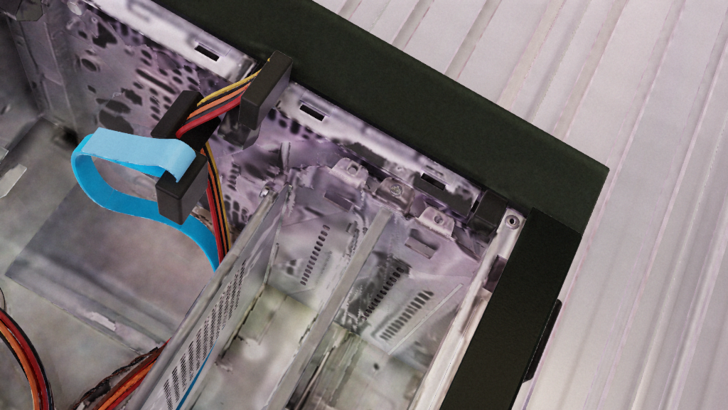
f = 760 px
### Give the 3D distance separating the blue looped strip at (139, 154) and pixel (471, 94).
122 mm

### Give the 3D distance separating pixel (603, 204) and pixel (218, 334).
268 mm

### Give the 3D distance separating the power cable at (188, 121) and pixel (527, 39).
322 mm

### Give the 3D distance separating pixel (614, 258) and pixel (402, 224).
238 mm

